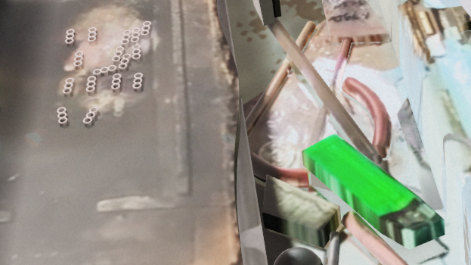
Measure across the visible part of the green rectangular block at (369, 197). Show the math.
Actual size ~ 2.4 cm
Edge pixels: (357, 213), (388, 173)
Size in the image = sqrt((388 - 357)**2 + (213 - 173)**2) = 51 px
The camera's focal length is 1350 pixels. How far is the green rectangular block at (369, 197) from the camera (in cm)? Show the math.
Depth = focal length * actual size / size in the image = 1350 * 2.4 / 51 = 63.5 cm
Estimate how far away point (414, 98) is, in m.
0.701
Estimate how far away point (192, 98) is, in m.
0.594
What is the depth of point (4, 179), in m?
0.553
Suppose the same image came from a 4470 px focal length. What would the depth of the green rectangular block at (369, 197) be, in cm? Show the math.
Depth = focal length * actual size / size in the image = 4470 * 2.4 / 51 = 210.4 cm
